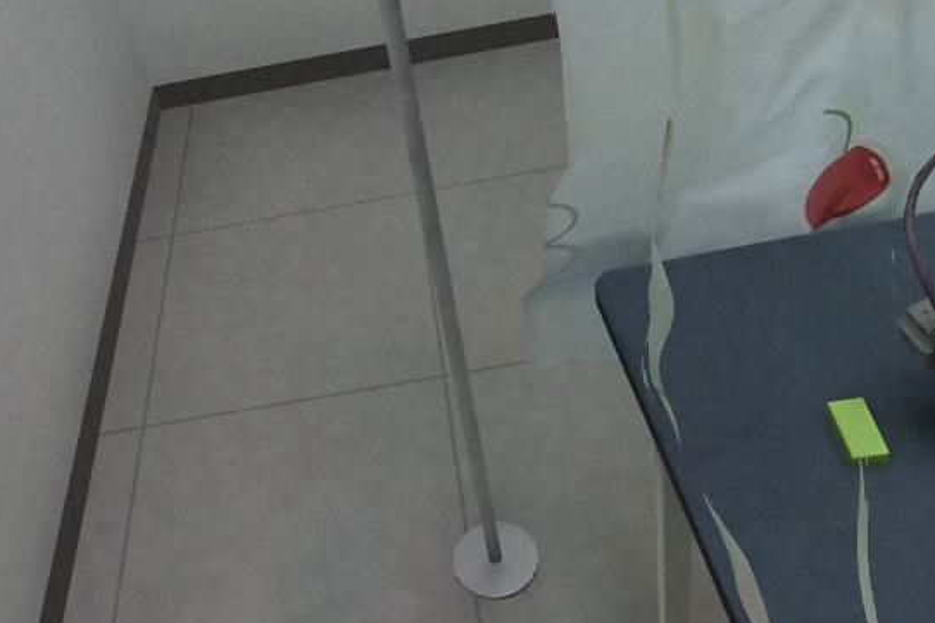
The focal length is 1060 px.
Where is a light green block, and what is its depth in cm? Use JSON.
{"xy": [847, 421], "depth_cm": 92.2}
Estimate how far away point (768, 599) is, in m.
0.823
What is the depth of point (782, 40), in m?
0.967
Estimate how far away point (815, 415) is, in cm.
94.9
